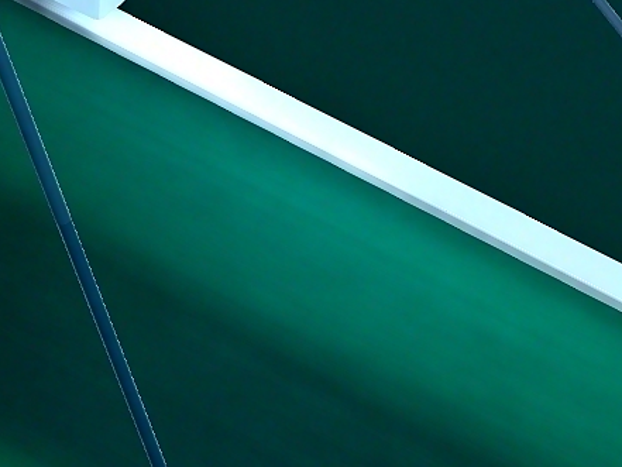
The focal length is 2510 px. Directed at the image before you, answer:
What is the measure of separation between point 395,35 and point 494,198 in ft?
0.584

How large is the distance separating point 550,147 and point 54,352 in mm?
409

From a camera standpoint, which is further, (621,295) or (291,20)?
(291,20)

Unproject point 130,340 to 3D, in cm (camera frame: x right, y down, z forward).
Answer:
(-12.1, 7.2, 168.7)

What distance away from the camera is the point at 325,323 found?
1.711 metres

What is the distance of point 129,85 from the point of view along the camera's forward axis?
1853 mm

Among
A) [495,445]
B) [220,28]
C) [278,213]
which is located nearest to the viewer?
[495,445]

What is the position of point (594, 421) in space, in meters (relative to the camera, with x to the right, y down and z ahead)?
(0.189, 0.125, 1.672)

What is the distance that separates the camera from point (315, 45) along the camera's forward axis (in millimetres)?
1894

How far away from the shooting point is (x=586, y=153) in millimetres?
1839

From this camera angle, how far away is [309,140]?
71.45 inches

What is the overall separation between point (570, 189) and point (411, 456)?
0.903 ft

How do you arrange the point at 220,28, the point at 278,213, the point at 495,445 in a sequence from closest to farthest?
1. the point at 495,445
2. the point at 278,213
3. the point at 220,28

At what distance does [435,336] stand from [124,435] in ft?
0.749

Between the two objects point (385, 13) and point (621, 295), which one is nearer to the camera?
point (621, 295)

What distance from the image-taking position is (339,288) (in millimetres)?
1734

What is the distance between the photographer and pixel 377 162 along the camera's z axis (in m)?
1.804

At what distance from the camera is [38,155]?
0.957 m

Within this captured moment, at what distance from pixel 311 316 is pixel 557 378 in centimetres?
17.3

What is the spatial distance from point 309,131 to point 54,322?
252 millimetres

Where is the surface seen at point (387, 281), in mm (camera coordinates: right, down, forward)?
(53, 33, 1742)

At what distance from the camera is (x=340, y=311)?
172.0cm

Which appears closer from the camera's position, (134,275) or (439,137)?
(134,275)
